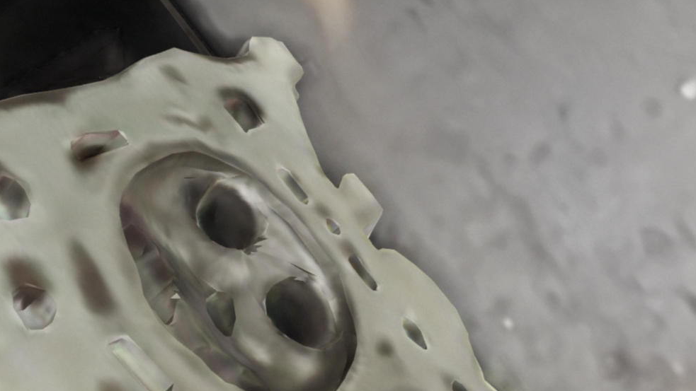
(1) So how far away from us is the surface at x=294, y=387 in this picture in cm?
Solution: 18.9cm
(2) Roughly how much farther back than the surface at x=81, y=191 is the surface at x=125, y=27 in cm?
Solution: 63.3cm
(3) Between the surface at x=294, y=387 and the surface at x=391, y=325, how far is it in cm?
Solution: 4.0cm
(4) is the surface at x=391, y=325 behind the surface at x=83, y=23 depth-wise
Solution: no
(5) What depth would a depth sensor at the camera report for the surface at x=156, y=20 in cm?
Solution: 80.1cm
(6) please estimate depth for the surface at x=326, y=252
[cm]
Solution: 21.7cm
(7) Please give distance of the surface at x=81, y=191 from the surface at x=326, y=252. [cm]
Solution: 7.6cm
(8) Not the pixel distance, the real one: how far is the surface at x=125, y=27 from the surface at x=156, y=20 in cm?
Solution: 3.2cm
